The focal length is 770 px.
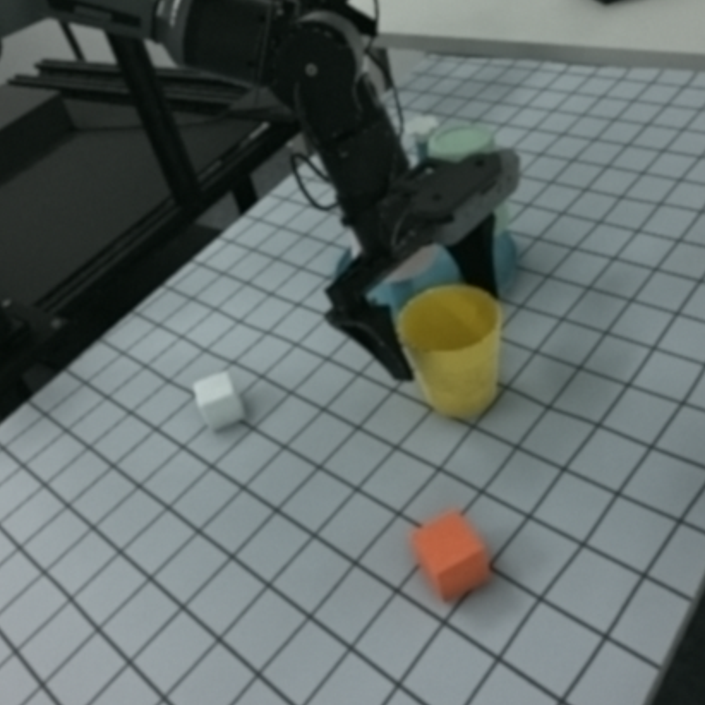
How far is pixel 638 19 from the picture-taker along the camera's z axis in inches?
43.04

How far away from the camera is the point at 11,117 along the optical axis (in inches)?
47.95

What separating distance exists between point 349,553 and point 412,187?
0.254 m

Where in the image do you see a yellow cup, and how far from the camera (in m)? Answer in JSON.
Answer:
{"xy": [460, 376], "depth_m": 0.570}

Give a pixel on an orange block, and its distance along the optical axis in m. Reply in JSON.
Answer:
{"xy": [448, 536], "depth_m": 0.496}

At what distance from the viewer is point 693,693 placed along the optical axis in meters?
1.145

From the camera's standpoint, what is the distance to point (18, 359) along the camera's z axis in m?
0.777

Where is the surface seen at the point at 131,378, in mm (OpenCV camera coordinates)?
(-213, 24, 733)

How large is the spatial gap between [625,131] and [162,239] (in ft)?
1.939

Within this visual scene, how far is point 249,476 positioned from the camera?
0.613 meters

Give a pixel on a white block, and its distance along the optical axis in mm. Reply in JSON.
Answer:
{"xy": [220, 412], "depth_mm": 647}

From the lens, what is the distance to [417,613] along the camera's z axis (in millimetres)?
501

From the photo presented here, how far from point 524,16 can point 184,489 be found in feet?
3.108

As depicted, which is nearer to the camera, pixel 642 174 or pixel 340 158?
pixel 340 158

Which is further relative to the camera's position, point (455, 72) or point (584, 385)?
point (455, 72)

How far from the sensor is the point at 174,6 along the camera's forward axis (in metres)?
0.478

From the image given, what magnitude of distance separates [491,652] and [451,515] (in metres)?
0.084

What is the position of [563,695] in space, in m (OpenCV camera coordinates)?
(0.118, 0.193, 0.448)

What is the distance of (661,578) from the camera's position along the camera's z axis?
485 mm

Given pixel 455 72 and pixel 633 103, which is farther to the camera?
pixel 455 72
